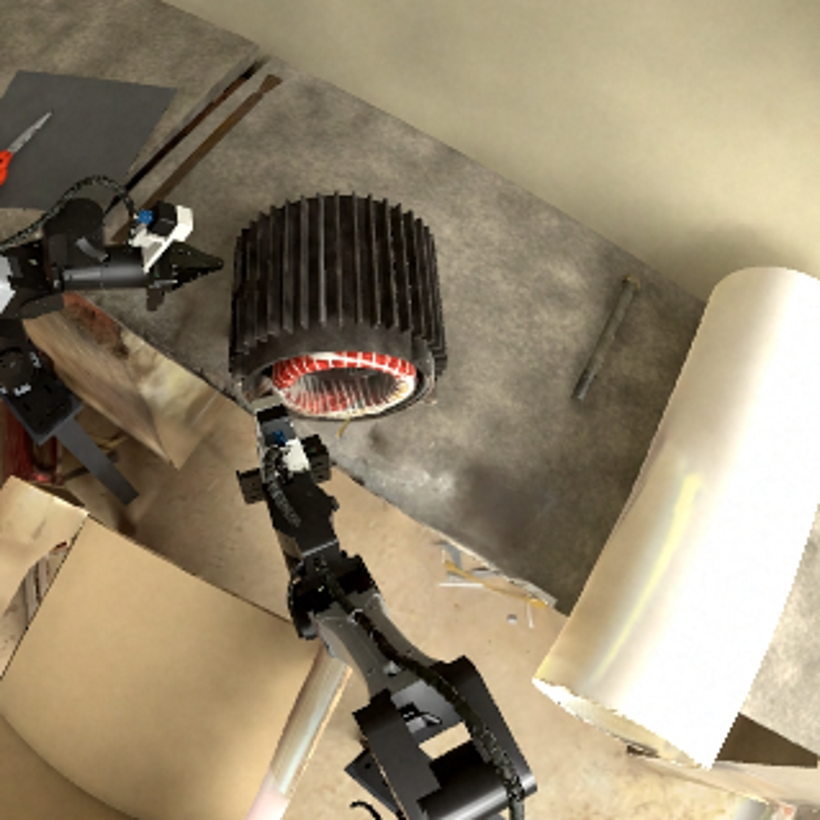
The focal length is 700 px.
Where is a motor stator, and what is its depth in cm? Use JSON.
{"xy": [327, 356], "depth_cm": 75.2}
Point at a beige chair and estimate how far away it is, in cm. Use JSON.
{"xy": [173, 728], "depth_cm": 100.1}
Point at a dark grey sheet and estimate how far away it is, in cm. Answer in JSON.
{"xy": [96, 132], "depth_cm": 115.4}
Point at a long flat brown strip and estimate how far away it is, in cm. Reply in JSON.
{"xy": [206, 147], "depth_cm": 115.3}
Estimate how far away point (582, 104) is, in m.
0.942
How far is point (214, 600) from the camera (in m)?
1.105
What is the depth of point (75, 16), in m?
1.313
